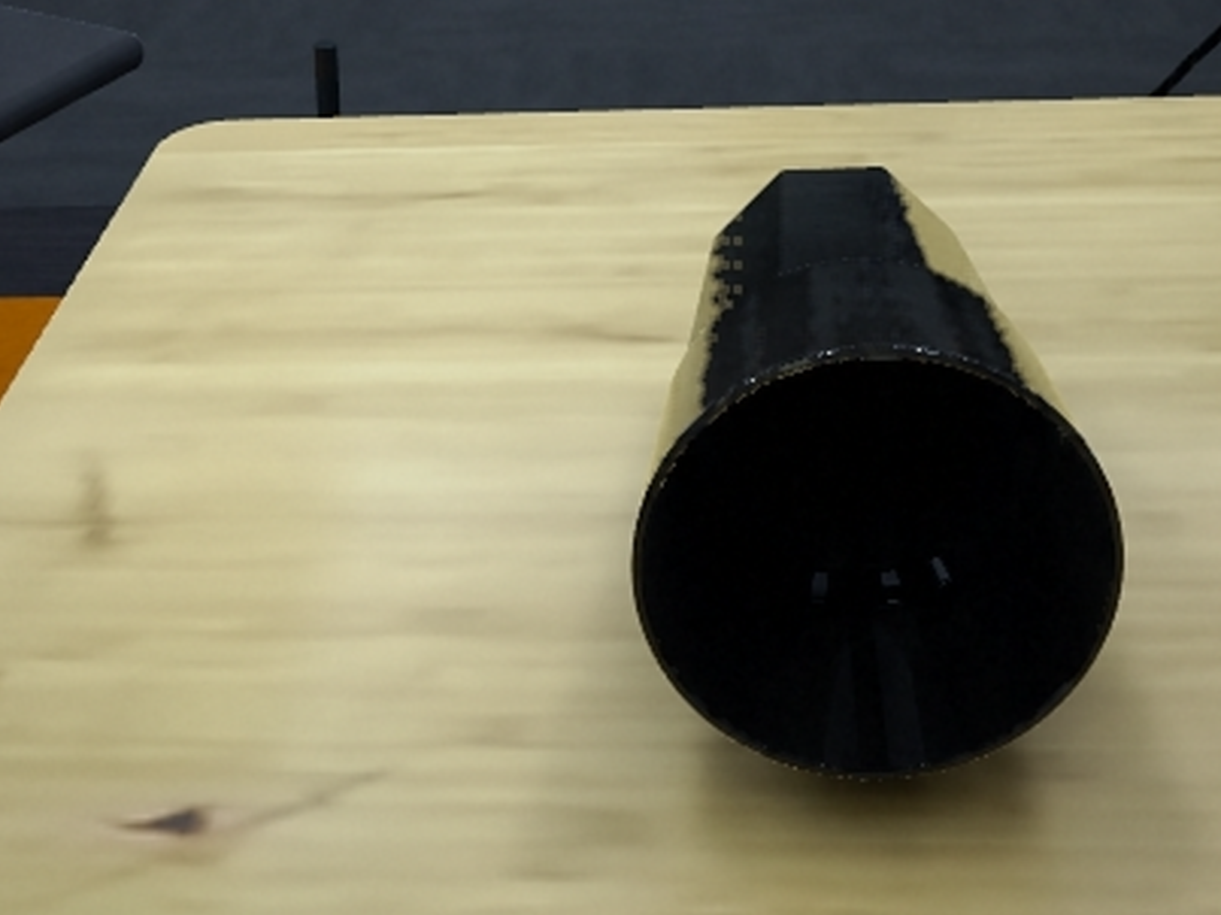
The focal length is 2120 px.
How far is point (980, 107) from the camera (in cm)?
58.6
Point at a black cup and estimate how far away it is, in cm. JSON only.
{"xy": [922, 580], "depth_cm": 38.6}
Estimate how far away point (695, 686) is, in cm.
34.4
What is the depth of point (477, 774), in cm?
35.8
